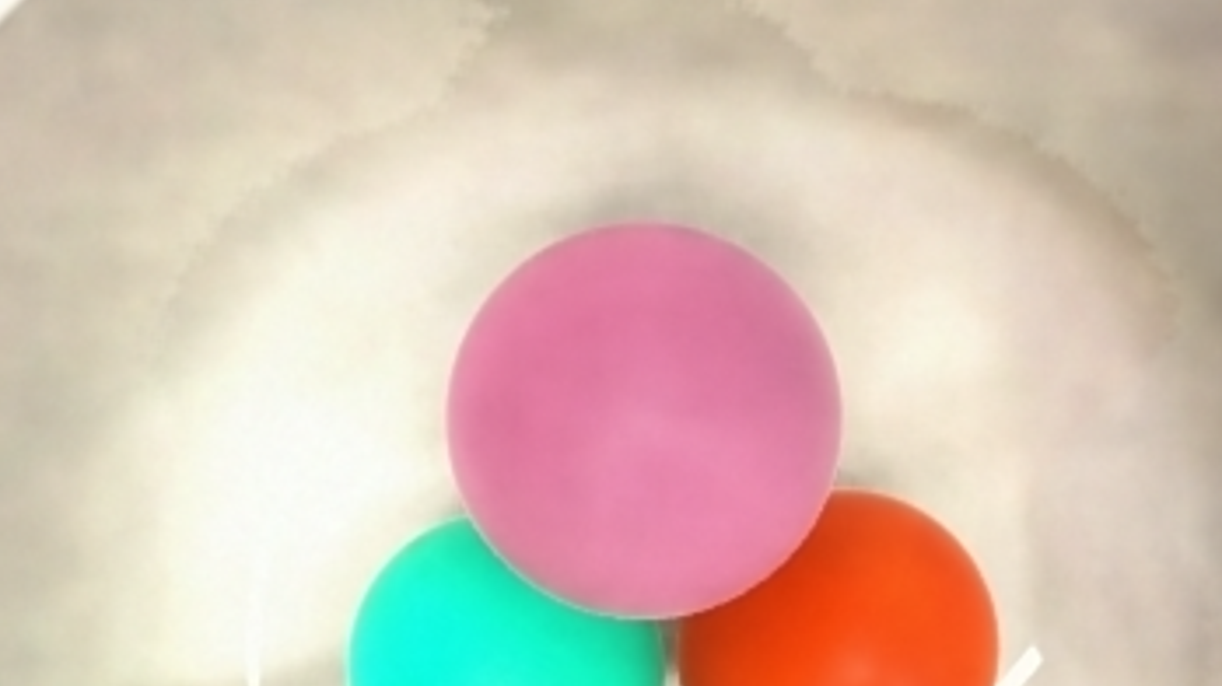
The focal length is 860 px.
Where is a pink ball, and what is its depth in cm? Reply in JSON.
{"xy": [660, 362], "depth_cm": 6.7}
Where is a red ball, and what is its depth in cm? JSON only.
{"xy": [831, 631], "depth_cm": 8.4}
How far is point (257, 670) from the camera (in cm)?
11.3
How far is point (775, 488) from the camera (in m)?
0.071
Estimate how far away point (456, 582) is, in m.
0.089
